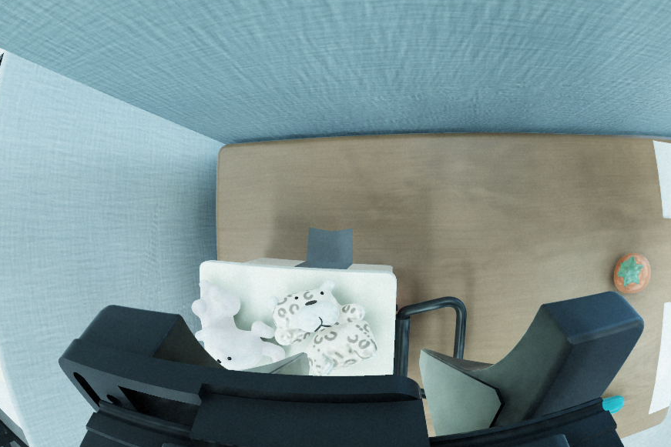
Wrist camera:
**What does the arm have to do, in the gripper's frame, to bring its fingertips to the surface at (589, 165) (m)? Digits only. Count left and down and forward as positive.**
(-0.24, -0.04, +0.17)

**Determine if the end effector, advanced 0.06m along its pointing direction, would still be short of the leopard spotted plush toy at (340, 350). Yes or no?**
no

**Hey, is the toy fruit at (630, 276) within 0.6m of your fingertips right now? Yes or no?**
yes

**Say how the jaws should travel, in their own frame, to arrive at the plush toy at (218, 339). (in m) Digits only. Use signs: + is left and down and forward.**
(+0.09, +0.03, +0.03)

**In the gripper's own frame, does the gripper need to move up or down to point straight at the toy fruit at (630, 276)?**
down

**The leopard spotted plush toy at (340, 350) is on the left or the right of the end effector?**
left

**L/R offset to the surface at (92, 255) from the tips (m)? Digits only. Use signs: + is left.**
+0.24

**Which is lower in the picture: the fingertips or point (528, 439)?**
point (528, 439)

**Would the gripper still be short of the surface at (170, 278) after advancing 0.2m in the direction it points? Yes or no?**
no

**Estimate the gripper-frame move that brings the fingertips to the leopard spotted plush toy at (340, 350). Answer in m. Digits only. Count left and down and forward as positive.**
(+0.01, +0.03, +0.03)

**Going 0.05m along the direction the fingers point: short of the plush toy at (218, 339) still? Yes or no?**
no

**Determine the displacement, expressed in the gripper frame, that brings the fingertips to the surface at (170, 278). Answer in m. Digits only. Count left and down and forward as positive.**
(+0.21, +0.08, +0.15)

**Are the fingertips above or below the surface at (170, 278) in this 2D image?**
below

